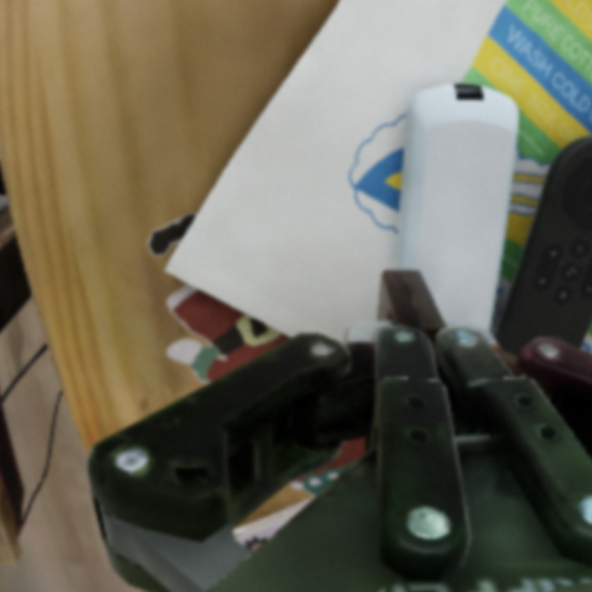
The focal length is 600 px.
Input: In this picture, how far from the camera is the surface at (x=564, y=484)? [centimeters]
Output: 7.8 cm
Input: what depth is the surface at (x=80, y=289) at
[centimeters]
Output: 23.2 cm
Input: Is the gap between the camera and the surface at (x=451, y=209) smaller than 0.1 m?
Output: No
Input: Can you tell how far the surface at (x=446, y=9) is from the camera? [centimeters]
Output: 17.9 cm
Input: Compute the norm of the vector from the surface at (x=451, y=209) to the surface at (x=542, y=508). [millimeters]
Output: 129 mm
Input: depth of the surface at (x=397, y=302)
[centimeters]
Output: 14.6 cm
